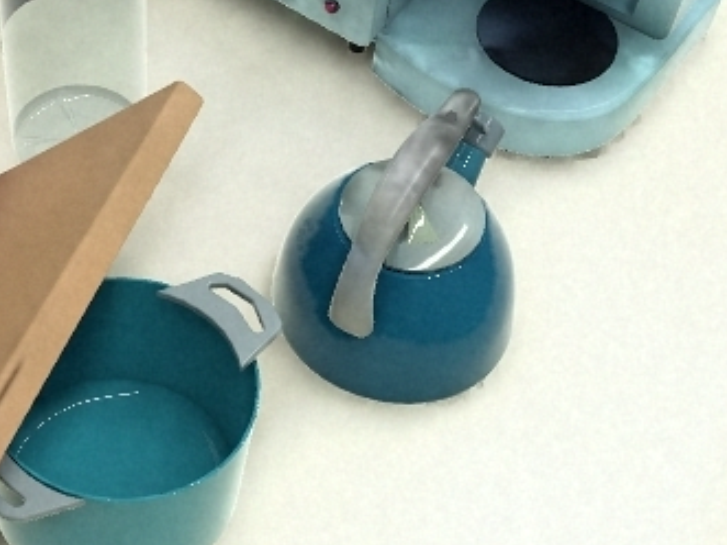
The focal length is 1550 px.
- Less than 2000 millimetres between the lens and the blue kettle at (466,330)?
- Yes.
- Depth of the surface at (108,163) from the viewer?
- 683 millimetres.
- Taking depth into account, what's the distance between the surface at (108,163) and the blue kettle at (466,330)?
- 188 millimetres.
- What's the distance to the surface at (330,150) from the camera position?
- 861 millimetres.
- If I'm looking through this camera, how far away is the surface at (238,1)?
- 924 millimetres.
